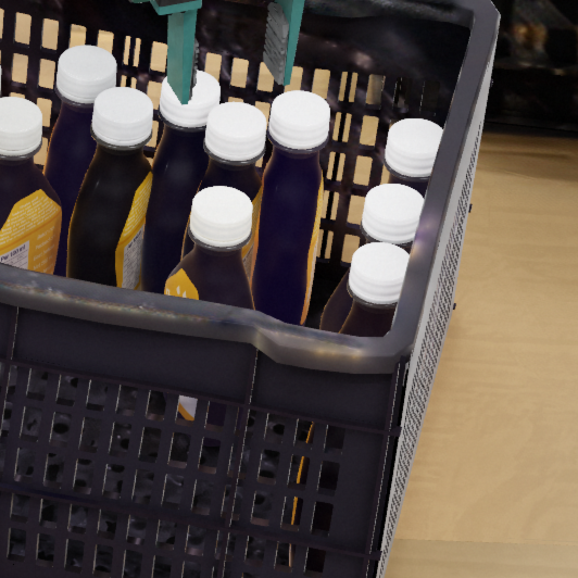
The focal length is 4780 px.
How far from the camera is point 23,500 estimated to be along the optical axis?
2.90 m

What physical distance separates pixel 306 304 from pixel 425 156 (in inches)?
5.85

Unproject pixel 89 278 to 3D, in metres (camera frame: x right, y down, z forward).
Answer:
(-0.125, -0.006, 2.984)

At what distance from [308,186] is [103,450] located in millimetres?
280

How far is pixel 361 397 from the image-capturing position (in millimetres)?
2709

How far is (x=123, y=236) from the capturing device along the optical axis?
2968mm

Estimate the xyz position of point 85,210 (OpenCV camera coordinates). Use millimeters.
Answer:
(-126, -49, 2965)

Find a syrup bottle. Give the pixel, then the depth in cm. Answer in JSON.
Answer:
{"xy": [306, 114], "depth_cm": 295.2}

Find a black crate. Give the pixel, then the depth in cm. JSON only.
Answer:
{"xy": [38, 424], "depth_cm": 295.9}

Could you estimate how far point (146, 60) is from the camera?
3003mm

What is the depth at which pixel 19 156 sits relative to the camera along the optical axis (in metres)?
2.92

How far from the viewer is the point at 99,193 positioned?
9.710 ft

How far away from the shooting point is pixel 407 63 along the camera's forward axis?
2.97 metres

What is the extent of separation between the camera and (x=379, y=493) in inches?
108.32
